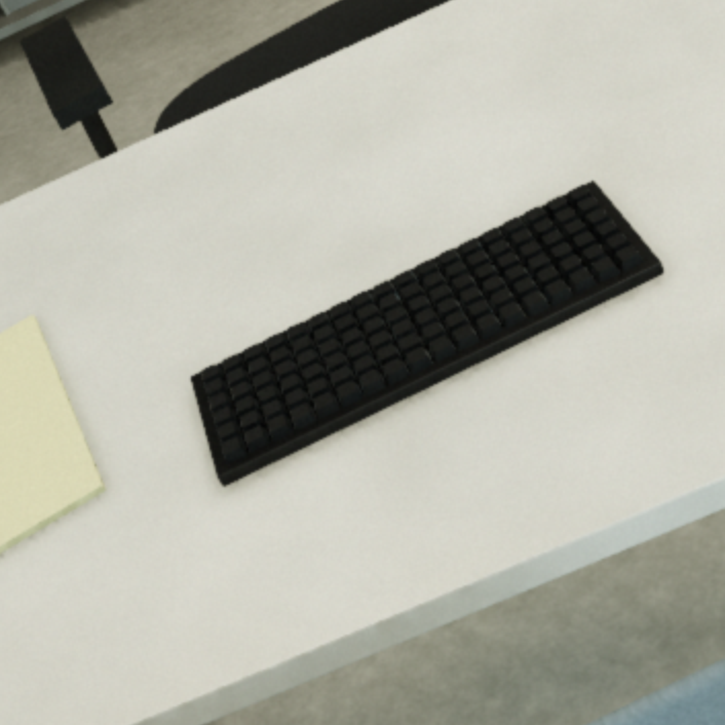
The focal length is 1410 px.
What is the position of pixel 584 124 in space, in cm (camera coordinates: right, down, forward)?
(19.0, -20.4, 120.7)

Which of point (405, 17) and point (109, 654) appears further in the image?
point (405, 17)

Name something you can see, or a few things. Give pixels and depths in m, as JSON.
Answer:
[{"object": "computer keyboard", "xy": [483, 298], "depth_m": 1.061}]

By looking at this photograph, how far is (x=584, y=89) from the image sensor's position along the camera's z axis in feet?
4.088

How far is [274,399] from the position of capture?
1064 millimetres

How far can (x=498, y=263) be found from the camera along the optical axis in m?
1.082

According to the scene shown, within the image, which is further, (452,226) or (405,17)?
(405,17)

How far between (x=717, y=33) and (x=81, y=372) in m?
0.628

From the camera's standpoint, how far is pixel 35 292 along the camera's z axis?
1.343m

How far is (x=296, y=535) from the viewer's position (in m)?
0.976

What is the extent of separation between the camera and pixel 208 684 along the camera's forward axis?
0.907 meters

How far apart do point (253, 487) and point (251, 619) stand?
0.122m

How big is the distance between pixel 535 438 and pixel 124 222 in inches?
22.71

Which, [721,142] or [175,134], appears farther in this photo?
[175,134]

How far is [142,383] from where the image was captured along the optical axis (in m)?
1.173

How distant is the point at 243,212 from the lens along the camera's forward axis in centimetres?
130.8

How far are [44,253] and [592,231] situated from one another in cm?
58.3

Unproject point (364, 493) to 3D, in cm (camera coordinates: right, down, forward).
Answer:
(0.1, 9.1, 98.1)
